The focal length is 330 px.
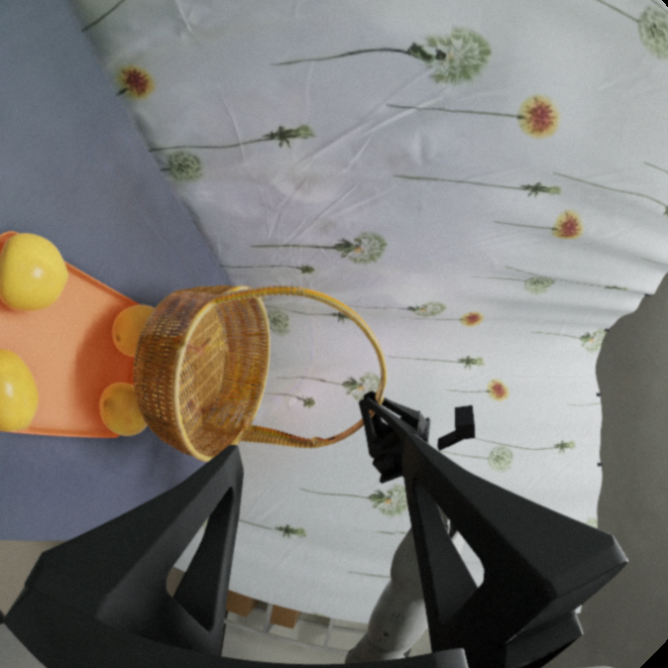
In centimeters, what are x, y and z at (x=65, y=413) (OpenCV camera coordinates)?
(-35.1, 11.0, 31.7)

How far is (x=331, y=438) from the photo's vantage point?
440 mm

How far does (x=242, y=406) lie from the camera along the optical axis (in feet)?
1.68

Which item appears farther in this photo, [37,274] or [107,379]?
[107,379]

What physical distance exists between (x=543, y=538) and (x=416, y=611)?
1.768 ft

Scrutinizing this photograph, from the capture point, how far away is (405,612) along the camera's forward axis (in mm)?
379

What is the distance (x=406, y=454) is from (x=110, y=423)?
1.384ft

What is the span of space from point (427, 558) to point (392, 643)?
0.56 meters

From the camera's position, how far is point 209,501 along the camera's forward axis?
73 millimetres

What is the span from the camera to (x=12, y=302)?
0.650ft

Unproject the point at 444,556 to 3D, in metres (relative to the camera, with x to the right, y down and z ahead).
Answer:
(0.033, 0.065, 0.076)

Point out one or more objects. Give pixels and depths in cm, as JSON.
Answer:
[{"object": "wicker basket", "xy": [218, 369], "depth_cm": 51.9}, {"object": "citrus fruit", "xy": [28, 265], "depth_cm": 19.6}]

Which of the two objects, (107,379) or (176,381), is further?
(107,379)

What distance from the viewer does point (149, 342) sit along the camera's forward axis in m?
0.32

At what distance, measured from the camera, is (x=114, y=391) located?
1.205 ft

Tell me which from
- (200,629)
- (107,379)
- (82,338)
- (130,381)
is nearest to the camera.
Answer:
(200,629)

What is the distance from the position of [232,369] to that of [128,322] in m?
0.21

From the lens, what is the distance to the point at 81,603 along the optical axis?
2.6 centimetres
